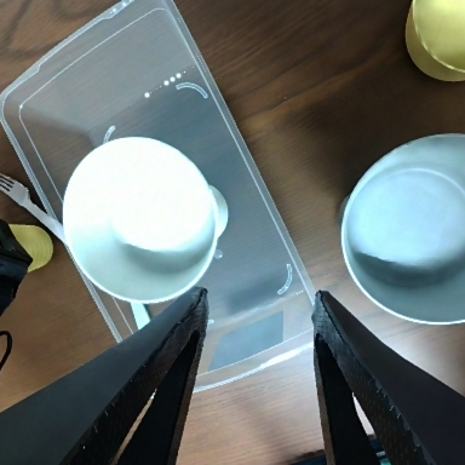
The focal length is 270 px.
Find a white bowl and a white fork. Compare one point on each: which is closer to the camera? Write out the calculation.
White bowl: at (154, 196), depth ≈ 23.4 cm
White fork: at (15, 191), depth ≈ 35.4 cm
Compare the depths: 23.4 < 35.4
Closer: white bowl
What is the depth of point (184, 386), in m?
0.076
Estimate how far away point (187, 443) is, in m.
0.369
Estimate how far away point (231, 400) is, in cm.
35.1
